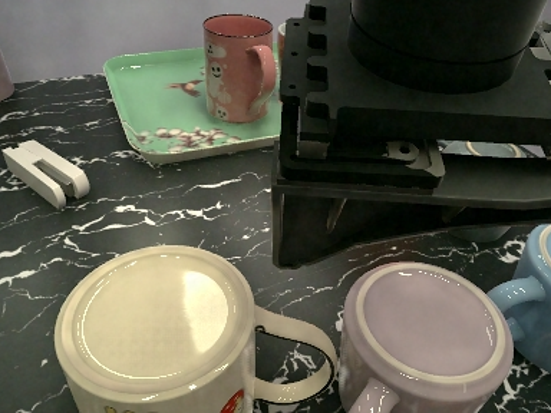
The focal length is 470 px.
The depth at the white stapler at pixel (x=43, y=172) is 50.0 cm.
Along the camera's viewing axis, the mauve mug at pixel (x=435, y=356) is 26.5 cm out.
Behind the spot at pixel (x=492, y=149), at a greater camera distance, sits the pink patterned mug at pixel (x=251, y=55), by 11.4 cm.
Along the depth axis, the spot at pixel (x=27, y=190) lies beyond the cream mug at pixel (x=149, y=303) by 24.5 cm.
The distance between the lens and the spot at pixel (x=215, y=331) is 24.4 cm.
